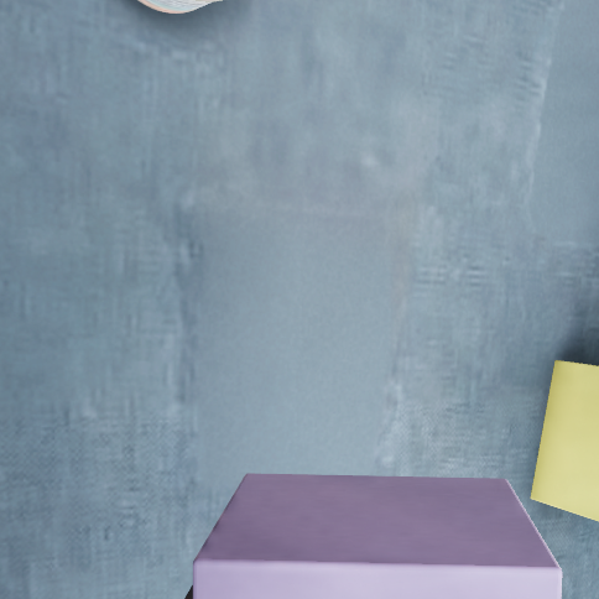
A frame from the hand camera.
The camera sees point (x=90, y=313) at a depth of 0.324 m.
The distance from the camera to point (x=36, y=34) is 0.312 m.
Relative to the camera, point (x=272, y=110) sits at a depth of 0.355 m.
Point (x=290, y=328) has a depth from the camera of 0.362 m.
